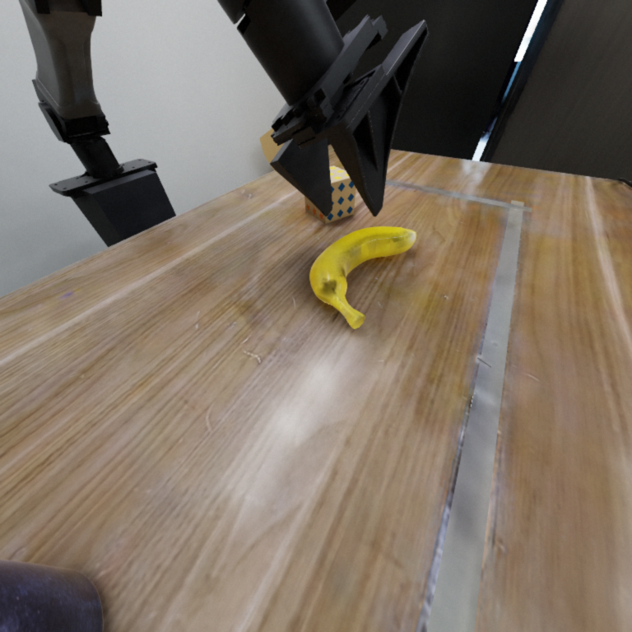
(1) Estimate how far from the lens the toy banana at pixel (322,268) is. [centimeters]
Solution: 23.9 cm.
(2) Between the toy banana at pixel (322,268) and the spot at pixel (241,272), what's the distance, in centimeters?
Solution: 10.9 cm.
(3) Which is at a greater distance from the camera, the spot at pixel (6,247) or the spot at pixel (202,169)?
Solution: The spot at pixel (202,169).
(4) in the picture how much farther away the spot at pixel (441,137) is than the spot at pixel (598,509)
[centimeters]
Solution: 130.2 cm.
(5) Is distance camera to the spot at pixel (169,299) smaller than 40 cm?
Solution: Yep.
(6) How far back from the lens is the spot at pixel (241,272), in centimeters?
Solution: 28.9 cm.
